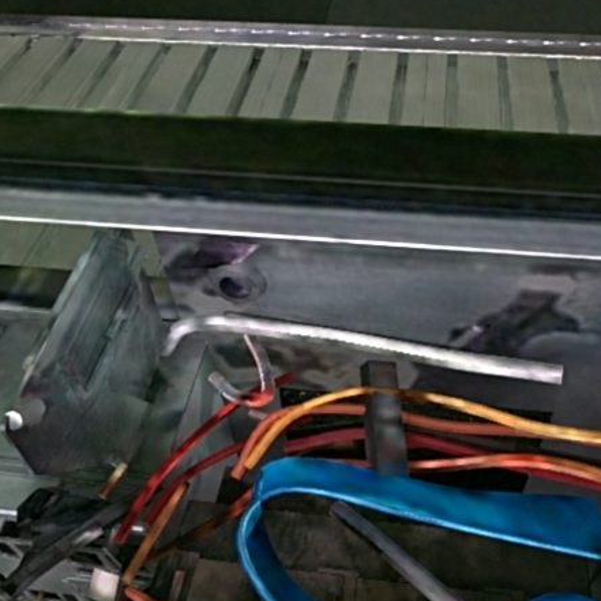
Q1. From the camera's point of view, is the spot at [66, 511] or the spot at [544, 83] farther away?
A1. The spot at [544, 83].

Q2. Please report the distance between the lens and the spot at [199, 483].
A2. 21.1 cm.

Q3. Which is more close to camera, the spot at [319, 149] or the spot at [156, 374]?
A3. The spot at [319, 149].

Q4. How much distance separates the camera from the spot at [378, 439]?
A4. 14.3 cm.

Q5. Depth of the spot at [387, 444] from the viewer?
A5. 14.2 cm.

